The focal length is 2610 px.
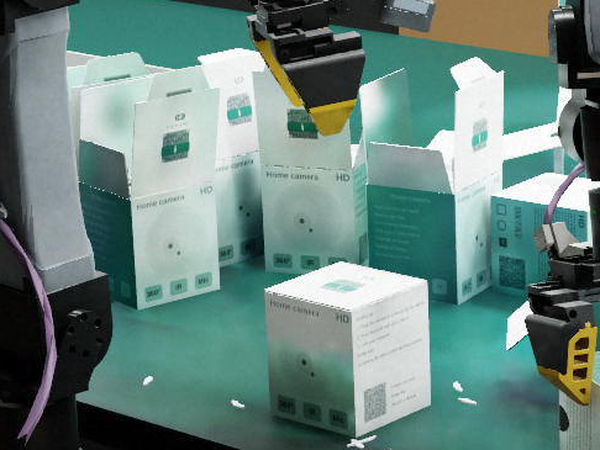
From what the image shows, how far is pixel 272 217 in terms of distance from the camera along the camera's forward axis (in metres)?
2.32

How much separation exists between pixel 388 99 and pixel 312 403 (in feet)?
1.31

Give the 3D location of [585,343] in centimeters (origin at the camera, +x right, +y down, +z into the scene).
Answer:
(19.1, 7.9, 174.5)

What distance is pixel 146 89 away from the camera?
7.516 feet

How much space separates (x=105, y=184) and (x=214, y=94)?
0.12 meters

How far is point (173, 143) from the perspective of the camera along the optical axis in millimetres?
2218

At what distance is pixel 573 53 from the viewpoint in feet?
5.71

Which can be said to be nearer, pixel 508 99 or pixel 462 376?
pixel 462 376

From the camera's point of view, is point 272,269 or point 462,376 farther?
point 272,269

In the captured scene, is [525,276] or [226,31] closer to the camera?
[525,276]

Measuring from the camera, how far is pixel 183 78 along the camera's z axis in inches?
86.61

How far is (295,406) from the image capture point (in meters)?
1.96

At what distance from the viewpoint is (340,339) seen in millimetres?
1909

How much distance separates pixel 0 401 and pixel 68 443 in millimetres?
56

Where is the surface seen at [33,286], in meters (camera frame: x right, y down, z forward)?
(-0.181, 0.042, 1.781)

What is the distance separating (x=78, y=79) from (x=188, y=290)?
0.23m

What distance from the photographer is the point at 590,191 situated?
1.77 m
